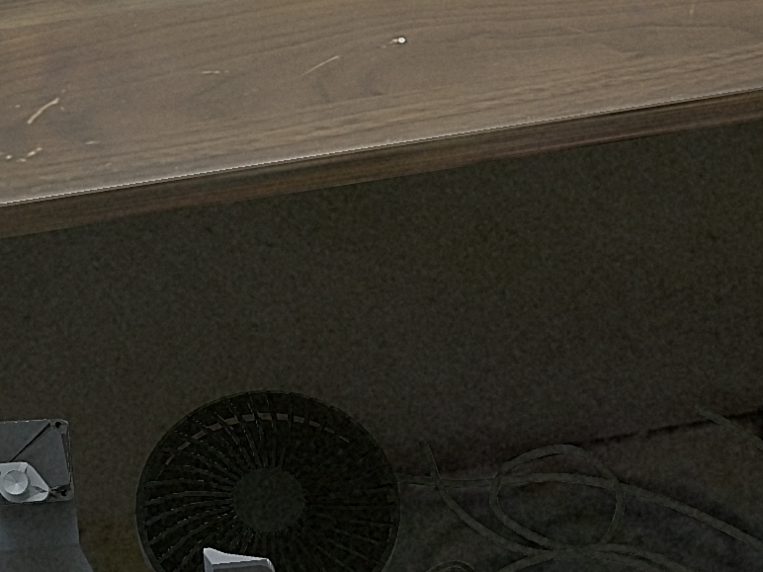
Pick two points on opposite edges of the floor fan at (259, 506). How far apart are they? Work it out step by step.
Physical size ~ 20.9 cm
Edge pixels: (145, 464), (392, 556)
Apparent size = sqrt((392 - 145)**2 + (556 - 464)**2) = 264 px
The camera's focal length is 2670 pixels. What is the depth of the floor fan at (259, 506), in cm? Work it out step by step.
Distance = focal length * physical size / apparent size = 2670 * 20.9 / 264 = 211.4 cm
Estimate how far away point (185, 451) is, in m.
2.104
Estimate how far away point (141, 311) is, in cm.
229.3
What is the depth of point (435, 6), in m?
1.328
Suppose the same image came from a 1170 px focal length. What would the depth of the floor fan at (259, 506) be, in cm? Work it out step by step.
Distance = focal length * physical size / apparent size = 1170 * 20.9 / 264 = 92.6 cm
